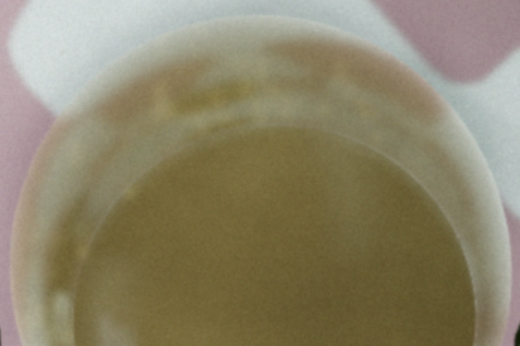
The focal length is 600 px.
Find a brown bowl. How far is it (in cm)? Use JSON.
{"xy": [249, 170], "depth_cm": 9.5}
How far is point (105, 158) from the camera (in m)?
0.10
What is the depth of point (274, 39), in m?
0.11
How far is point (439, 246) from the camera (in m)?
0.10
